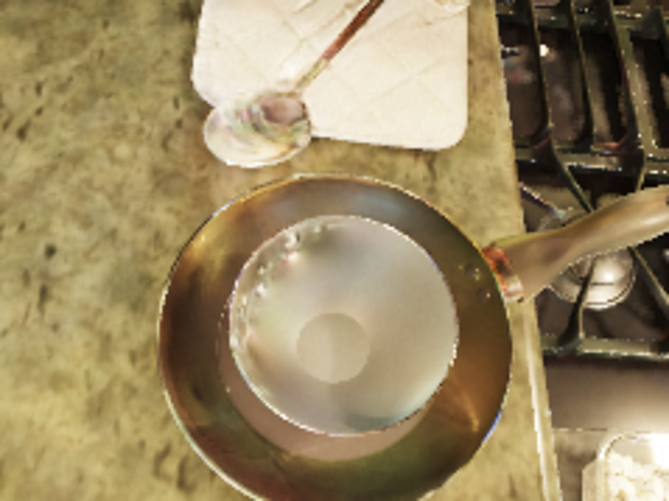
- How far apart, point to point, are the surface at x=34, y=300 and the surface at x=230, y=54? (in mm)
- The direct distance between the surface at x=34, y=300 and the surface at x=230, y=54 works out to 221 mm.
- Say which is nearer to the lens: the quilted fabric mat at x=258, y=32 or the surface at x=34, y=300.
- Weighing the quilted fabric mat at x=258, y=32 against the surface at x=34, y=300 for camera distance, the nearer is the surface at x=34, y=300.
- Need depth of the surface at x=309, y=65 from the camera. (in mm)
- The camera sees the surface at x=309, y=65 at a depth of 439 mm.
